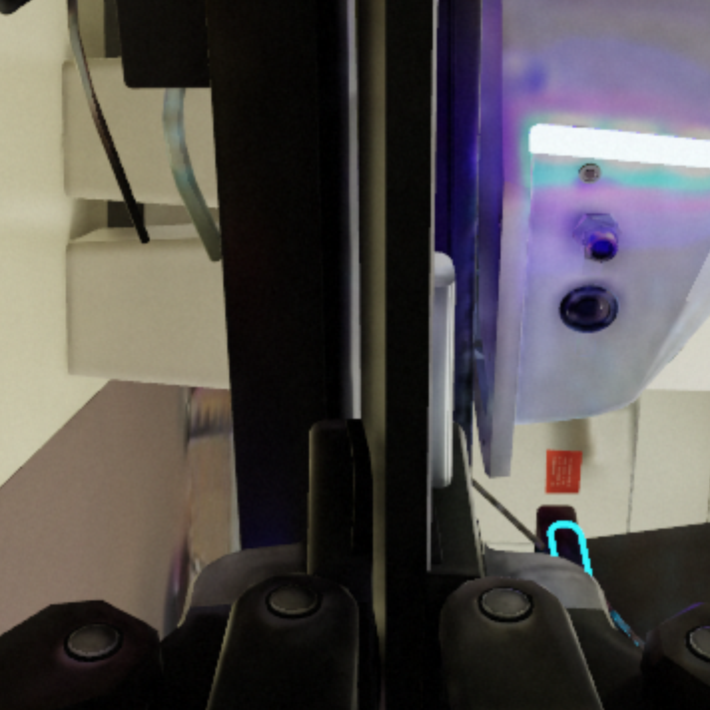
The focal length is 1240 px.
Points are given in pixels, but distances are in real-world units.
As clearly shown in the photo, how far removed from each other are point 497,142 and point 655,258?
2.96 inches

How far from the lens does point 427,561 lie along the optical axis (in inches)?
5.09

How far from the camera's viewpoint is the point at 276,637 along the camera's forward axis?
115 millimetres

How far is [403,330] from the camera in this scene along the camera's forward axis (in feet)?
0.39

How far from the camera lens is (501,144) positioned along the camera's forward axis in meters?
0.42

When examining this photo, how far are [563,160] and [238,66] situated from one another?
259 millimetres

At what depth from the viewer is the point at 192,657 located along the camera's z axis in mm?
122

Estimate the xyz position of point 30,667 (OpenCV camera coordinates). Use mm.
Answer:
(-28, 27, 112)

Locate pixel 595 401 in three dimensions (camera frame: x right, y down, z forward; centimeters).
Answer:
(9.8, 1.8, 50.9)

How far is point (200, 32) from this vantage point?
28.3 centimetres

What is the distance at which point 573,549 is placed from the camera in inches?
33.04

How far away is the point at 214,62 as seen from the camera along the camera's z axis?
0.19m

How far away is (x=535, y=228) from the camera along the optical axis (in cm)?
45.4

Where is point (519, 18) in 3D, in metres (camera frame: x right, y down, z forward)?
(0.059, -0.119, 0.431)
